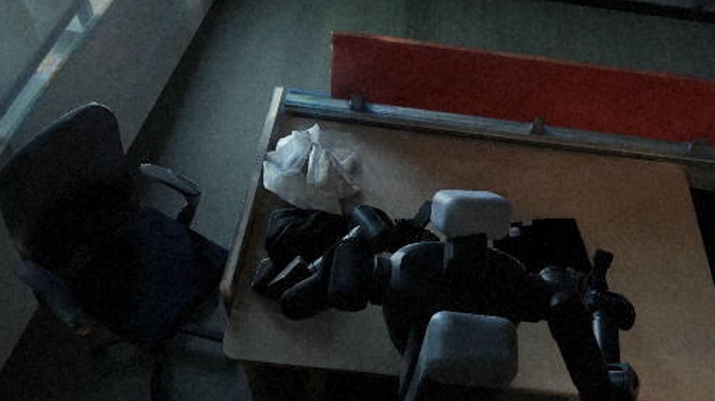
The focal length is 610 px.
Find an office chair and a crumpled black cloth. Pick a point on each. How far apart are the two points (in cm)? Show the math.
Office chair: at (81, 174), depth: about 187.6 cm
Crumpled black cloth: at (275, 227), depth: about 193.5 cm
Offset across the image: about 60.6 cm
Depth offset = 193.5 - 187.6 = 5.9 cm
Distance = sqrt(offset across the image^2 + depth offset^2) = sqrt(60.6^2 + 5.9^2) = 60.9 cm
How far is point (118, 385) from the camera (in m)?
2.353
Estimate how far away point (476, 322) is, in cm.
104.3
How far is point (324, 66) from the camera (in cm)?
353.6
